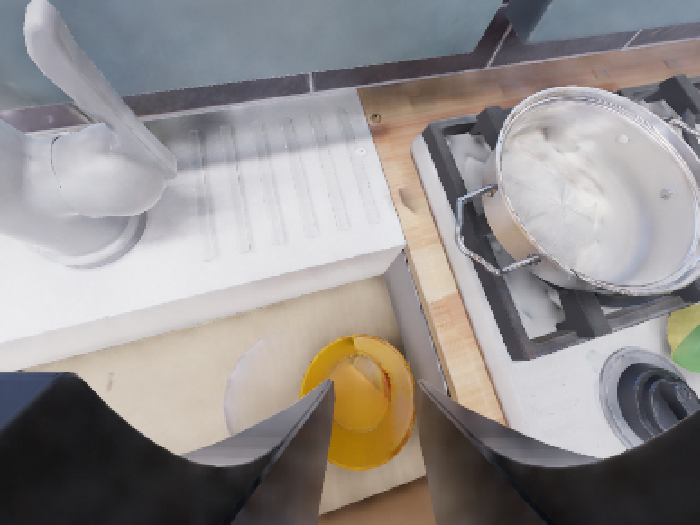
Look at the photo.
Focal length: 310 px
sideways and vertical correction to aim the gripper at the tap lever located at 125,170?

left: 3.8 inches / up: 3.0 inches

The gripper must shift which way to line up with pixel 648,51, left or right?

right

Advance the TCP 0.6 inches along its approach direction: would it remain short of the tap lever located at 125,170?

yes

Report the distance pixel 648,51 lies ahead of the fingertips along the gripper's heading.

8.5 inches

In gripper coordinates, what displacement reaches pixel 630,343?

right: 5.2 inches / down: 0.6 inches / forward: 1.4 inches

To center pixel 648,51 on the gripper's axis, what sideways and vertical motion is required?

right: 9.1 inches / up: 5.0 inches

